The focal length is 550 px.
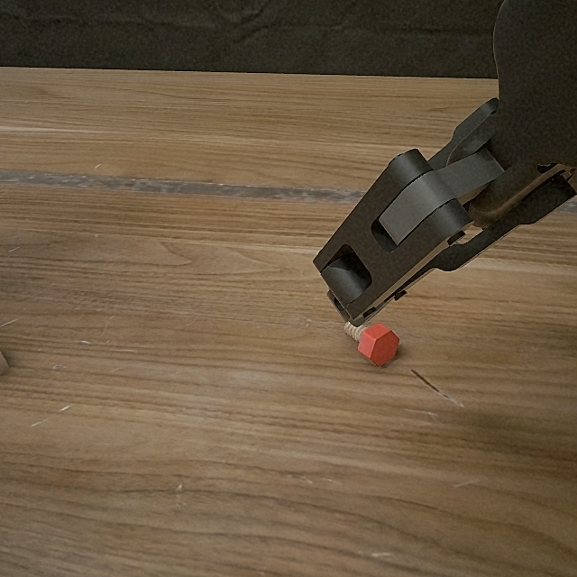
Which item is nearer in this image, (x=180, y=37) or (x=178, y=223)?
(x=178, y=223)

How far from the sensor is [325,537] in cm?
26.8

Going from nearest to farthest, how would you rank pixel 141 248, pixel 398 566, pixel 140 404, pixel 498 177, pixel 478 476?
1. pixel 498 177
2. pixel 398 566
3. pixel 478 476
4. pixel 140 404
5. pixel 141 248

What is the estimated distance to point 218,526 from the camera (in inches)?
10.81

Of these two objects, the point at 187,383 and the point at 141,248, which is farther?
the point at 141,248

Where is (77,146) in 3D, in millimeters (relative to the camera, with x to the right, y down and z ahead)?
(-222, -150, 575)

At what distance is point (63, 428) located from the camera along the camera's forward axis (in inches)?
12.65

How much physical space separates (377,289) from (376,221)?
0.021 meters

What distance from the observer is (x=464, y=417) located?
0.314 metres

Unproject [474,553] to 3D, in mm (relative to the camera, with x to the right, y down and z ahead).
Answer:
(89, 126, 260)

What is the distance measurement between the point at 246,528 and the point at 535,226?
32.4cm

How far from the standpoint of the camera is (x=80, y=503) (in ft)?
0.942

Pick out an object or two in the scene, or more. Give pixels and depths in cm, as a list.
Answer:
- red screw (379,343): 33.1 cm

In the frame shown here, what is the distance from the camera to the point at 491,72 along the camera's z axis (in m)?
0.665

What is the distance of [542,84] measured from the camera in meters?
0.129

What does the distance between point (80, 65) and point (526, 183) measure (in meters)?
0.759

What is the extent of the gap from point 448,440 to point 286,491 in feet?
0.310

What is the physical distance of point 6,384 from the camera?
348 millimetres
